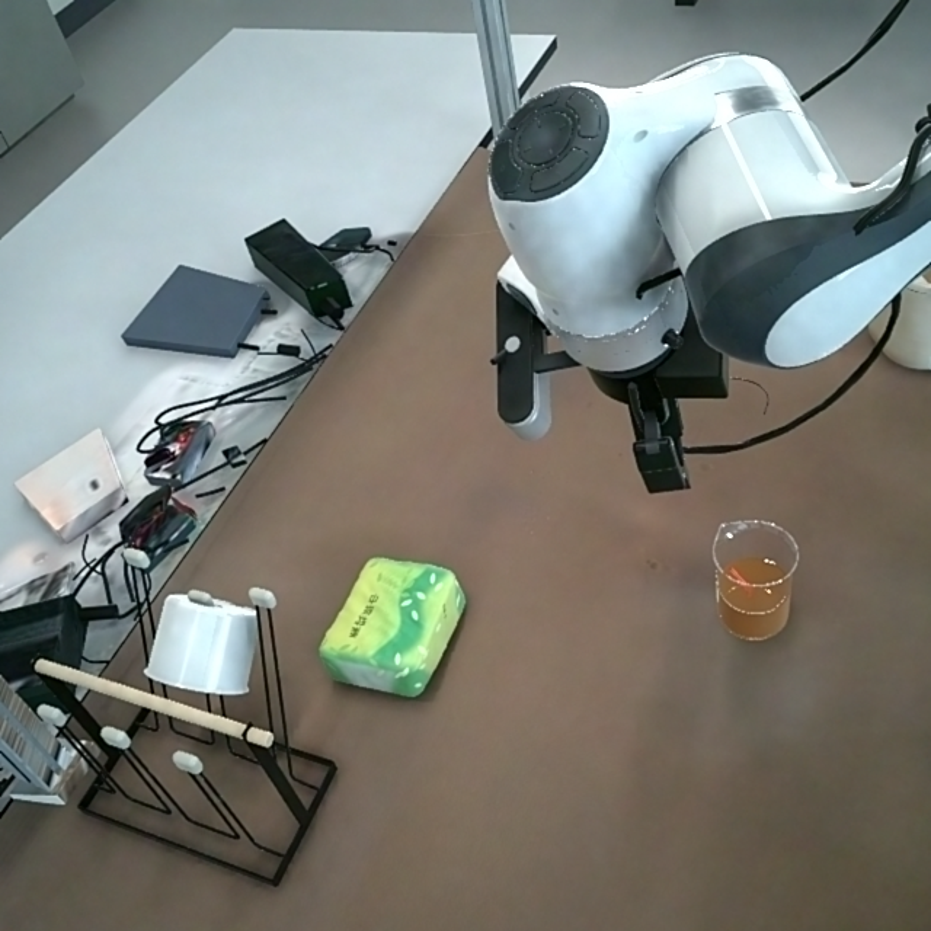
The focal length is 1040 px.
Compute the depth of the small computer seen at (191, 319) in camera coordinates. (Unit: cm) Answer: 151.2 centimetres
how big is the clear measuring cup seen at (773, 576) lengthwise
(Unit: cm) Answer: 11.7 centimetres
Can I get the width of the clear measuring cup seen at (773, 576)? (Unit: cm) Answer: 6.8 centimetres
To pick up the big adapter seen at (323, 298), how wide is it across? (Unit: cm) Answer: 8.1 centimetres
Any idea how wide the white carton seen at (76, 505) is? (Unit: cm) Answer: 11.3 centimetres
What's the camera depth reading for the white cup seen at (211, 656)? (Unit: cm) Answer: 92.7 centimetres
